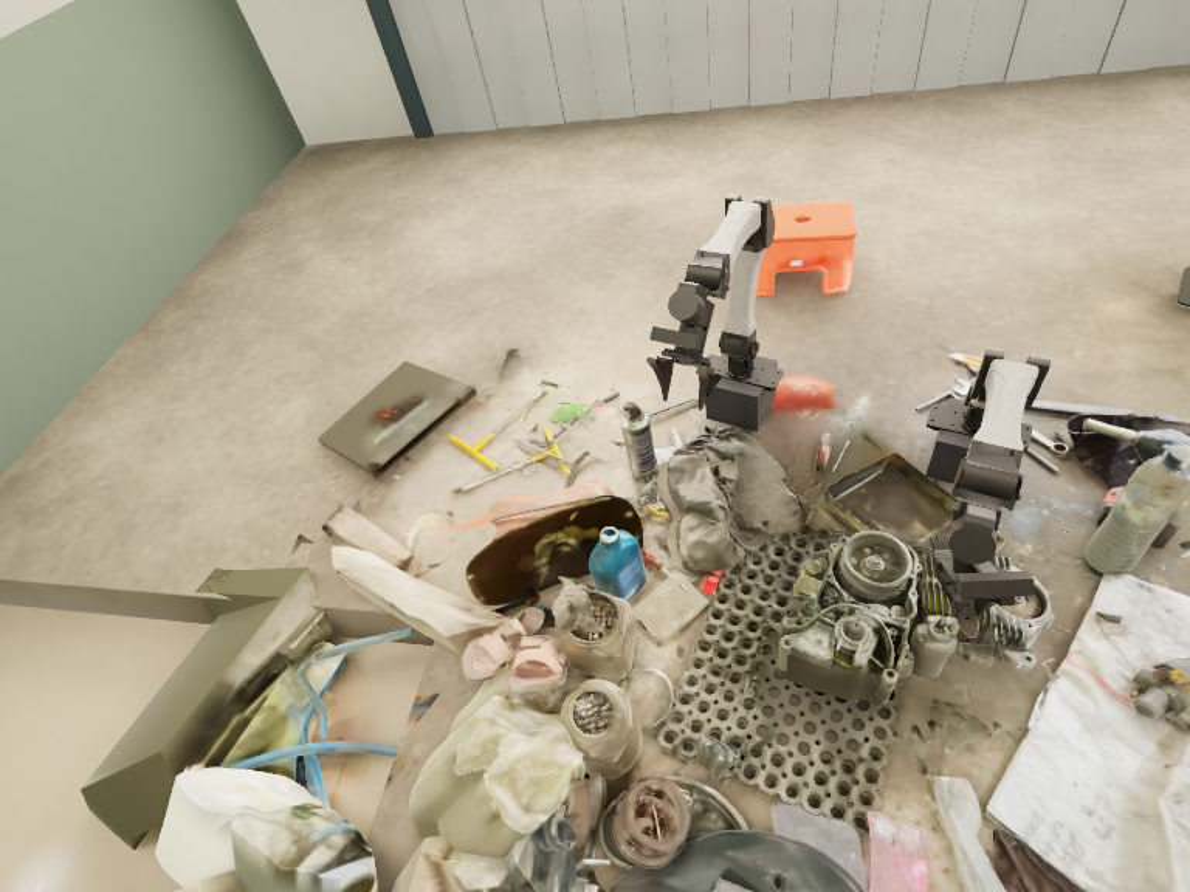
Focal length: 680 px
What's the grasp width for the cloudy plastic jar at pixel x=608, y=762, in cm? Roughly is fine.
=> 12 cm.
The dark brown oval panel at pixel x=527, y=541 — depth, in cm? Roughly is fine.
=> 141 cm.
In this image, which is closer: the dark grey rectangular slab or the translucent whitish strip at pixel x=959, y=795?
=> The translucent whitish strip.
